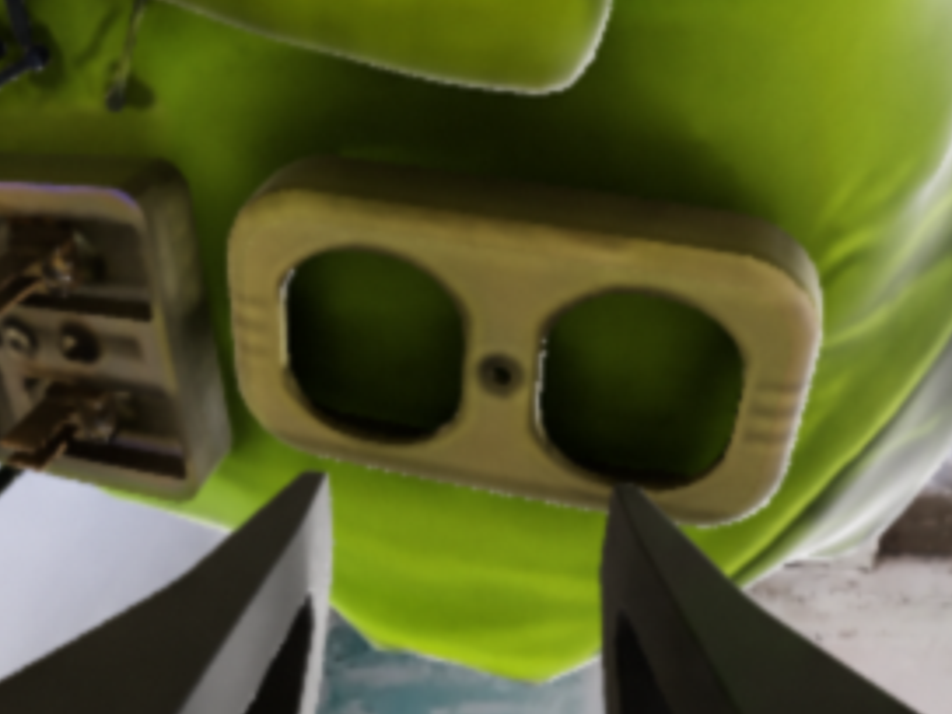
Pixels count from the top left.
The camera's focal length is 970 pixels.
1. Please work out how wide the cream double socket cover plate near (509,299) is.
The cream double socket cover plate near (509,299): about 4.7 cm.
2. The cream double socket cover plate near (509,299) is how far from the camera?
Roughly 12.9 cm.
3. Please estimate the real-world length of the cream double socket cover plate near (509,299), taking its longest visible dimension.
Roughly 8.3 cm.
